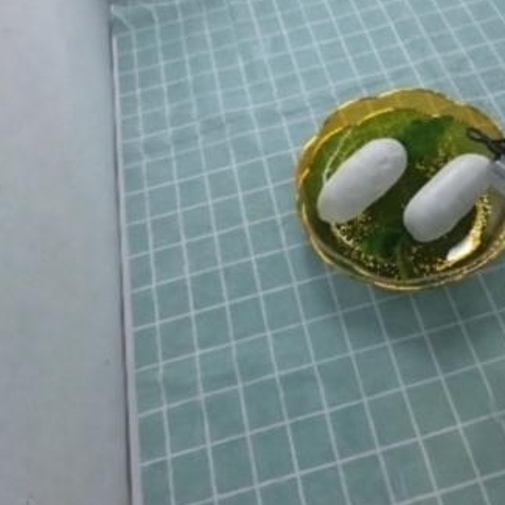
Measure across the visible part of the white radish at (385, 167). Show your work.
Actual span ≈ 5.4 cm
Opposite edges: (365, 144), (396, 180)
Apparent span = sqrt((396 - 365)^2 + (180 - 144)^2) = 48 px
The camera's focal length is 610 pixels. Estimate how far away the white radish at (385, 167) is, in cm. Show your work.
Distance = focal length * actual span / apparent span = 610 * 5.4 / 48 = 68.6 cm
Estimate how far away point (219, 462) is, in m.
0.582
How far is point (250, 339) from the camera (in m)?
0.653
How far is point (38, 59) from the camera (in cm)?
65.7
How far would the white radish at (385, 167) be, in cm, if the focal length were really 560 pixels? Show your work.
Distance = focal length * actual span / apparent span = 560 * 5.4 / 48 = 63.0 cm
